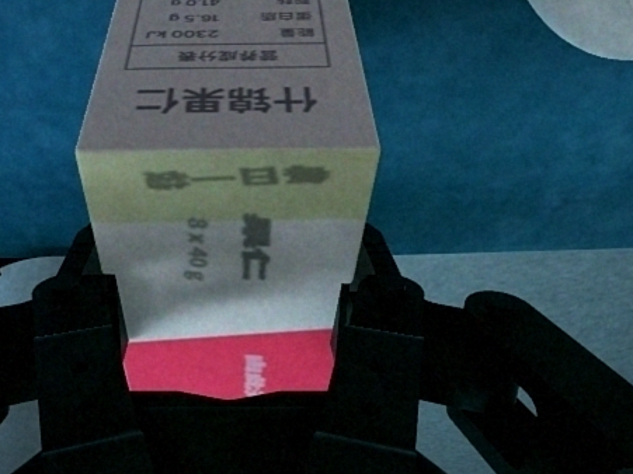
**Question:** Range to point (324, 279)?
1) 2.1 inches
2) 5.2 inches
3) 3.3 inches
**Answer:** 2)

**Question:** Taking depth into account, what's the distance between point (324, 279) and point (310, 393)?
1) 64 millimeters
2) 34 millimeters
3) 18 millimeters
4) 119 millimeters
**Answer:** 2)

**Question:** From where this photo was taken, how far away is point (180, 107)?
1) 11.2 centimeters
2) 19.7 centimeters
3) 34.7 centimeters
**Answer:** 1)

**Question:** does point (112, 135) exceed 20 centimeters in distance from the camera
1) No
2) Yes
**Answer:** 1)

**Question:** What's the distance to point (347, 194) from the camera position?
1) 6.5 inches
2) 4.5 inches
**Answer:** 2)

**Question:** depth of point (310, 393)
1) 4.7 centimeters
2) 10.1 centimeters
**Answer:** 2)

